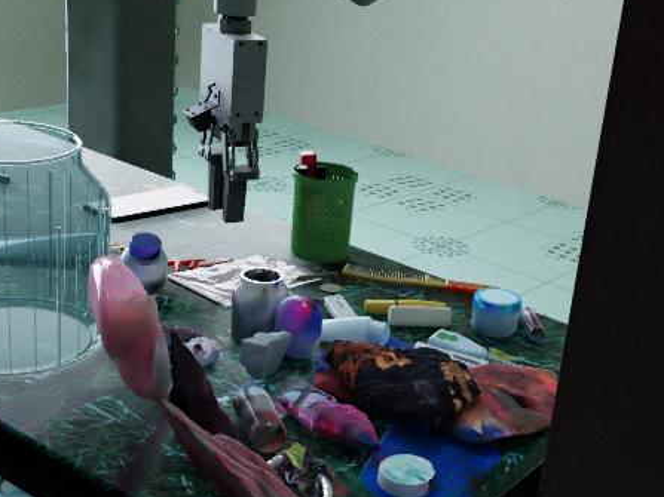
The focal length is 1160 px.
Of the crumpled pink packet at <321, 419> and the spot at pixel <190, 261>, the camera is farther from the spot at pixel <190, 261>.
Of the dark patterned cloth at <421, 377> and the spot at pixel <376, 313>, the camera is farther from the spot at pixel <376, 313>.
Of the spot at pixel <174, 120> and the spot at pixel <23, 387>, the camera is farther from the spot at pixel <174, 120>.
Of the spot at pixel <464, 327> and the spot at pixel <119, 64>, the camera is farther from the spot at pixel <119, 64>.
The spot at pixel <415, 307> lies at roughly 1.28 meters from the camera.
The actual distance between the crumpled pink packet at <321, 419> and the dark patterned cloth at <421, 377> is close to 0.11 meters.
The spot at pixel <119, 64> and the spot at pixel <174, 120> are 0.23 meters apart.
